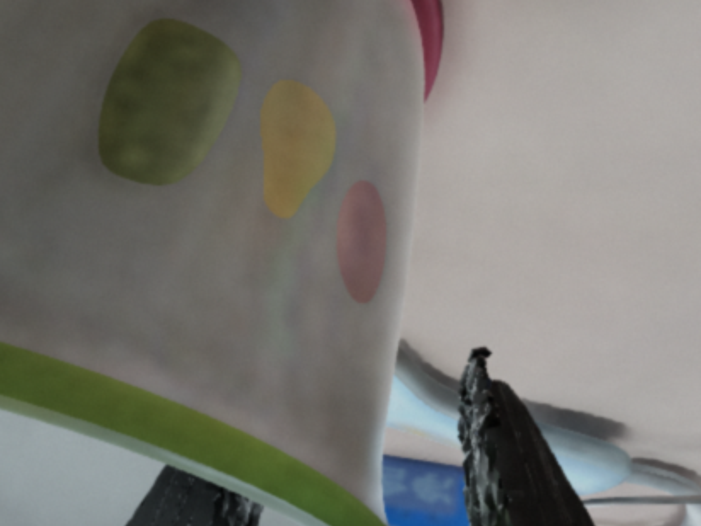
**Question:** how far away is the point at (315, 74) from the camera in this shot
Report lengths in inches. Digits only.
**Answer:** 3.8

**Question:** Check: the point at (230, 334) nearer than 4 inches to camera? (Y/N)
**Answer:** Y

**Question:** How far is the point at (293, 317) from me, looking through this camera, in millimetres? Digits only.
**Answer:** 82

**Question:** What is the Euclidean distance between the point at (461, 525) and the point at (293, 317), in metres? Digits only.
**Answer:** 0.261

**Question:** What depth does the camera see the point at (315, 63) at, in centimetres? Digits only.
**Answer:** 9.7

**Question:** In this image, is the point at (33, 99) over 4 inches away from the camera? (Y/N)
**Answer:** N

